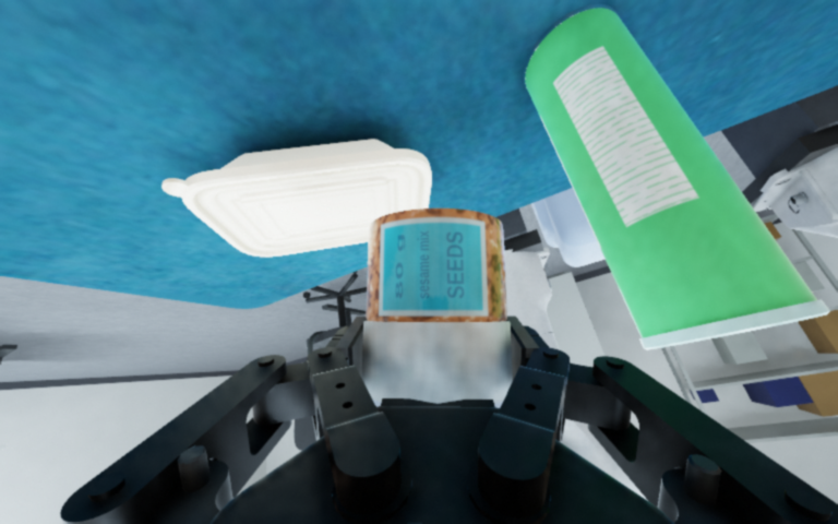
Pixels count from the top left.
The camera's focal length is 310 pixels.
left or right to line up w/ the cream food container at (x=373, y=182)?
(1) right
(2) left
(2)
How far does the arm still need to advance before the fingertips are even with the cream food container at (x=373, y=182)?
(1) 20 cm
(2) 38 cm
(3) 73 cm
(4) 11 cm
(4)
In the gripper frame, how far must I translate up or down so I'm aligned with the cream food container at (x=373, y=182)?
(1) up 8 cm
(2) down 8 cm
(1)
